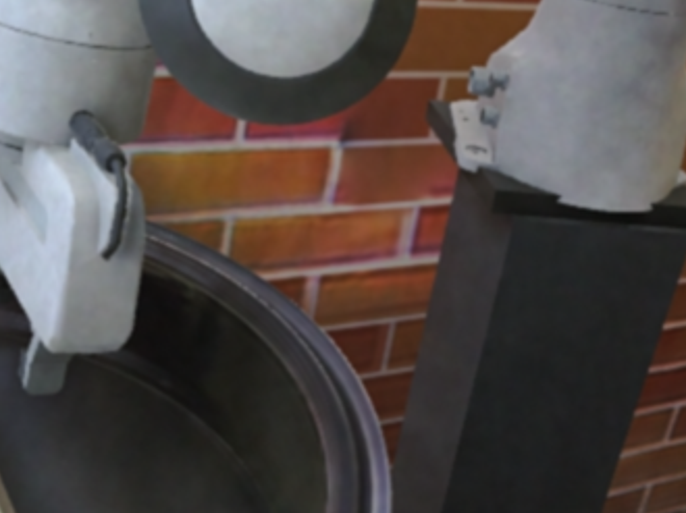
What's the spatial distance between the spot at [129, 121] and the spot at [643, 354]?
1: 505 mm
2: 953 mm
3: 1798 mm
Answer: 1
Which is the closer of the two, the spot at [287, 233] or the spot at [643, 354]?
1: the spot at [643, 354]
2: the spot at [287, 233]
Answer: 1
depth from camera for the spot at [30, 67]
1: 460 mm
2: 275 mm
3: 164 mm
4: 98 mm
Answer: 1
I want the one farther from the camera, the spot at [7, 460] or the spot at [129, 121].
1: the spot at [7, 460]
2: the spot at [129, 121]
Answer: 1
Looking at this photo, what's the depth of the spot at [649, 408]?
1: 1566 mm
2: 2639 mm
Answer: 1
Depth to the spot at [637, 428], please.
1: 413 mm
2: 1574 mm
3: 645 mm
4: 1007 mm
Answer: 2
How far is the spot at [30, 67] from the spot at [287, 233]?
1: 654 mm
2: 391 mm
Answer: 1
